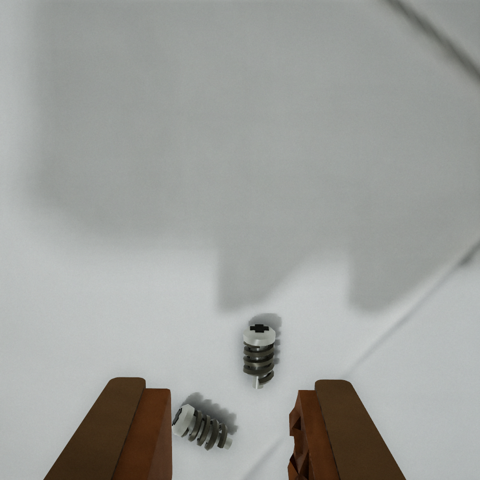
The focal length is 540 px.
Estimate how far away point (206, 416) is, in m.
0.096
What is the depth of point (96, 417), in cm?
5.6
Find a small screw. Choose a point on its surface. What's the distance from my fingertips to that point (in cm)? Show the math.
Where the fingertips would meet: pixel (229, 432), depth ~ 6.6 cm
Small screw: pixel (204, 432), depth ~ 9.4 cm
Forward = object depth - fingertip depth = 9.4 - 6.6 = 2.8 cm
Right of the fingertips ~ -0.5 cm
Down from the fingertips ~ 1.0 cm
Straight-line distance = sqrt(forward**2 + right**2 + down**2) = sqrt(2.8**2 + (-0.5)**2 + 1.0**2) = 3.0 cm
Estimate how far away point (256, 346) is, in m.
0.090
